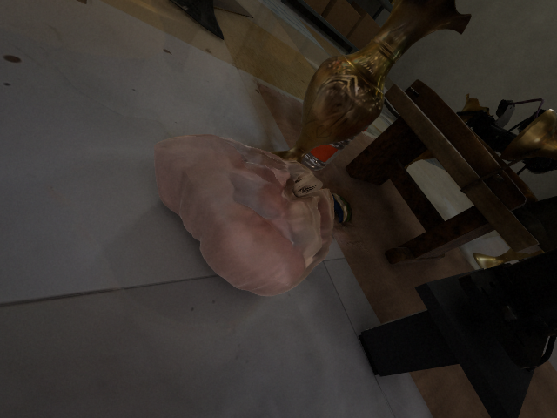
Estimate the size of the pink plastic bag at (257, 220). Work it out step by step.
Physical span ≈ 19.2 cm
Endpoints: (157, 187), (329, 245)
Apparent span = √((329 - 157)² + (245 - 187)²) = 182 px
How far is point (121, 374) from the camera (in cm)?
18.6
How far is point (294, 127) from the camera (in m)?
0.66
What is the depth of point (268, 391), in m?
0.24
